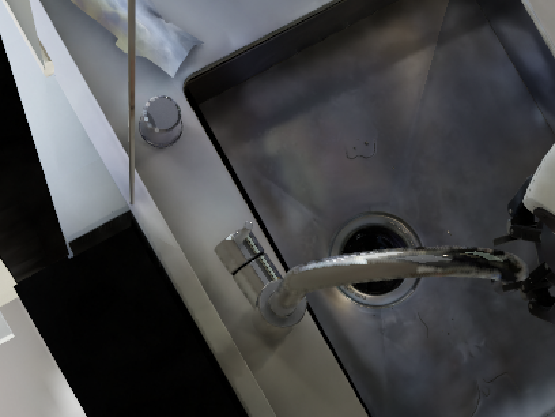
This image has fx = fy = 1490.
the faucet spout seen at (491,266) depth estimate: 4.4 ft.
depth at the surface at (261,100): 6.2 ft.
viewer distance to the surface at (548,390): 6.1 ft.
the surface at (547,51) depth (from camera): 5.9 ft.
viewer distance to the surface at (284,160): 6.2 ft.
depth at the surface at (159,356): 5.5 ft.
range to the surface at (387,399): 6.1 ft.
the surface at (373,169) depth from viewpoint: 6.2 ft.
